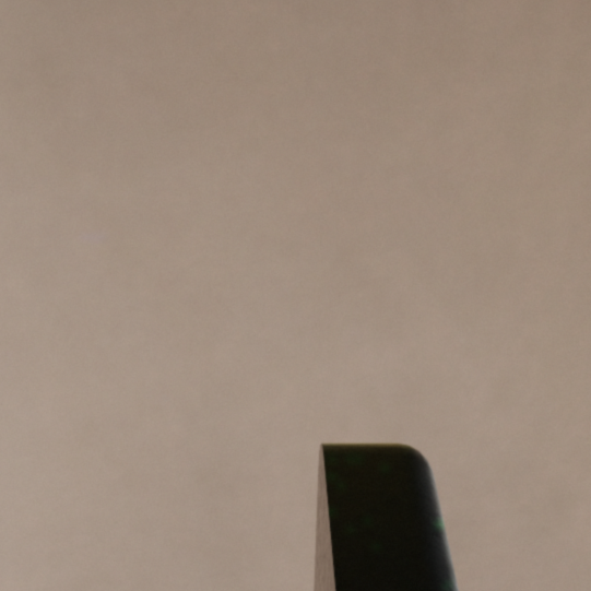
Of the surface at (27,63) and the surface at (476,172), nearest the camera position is the surface at (27,63).
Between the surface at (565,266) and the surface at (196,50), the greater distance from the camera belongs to the surface at (565,266).
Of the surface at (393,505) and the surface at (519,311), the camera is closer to the surface at (393,505).
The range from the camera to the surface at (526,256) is 33.1 cm.
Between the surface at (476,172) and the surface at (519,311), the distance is 4.5 cm.
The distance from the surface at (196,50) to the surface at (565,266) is 11.9 cm.
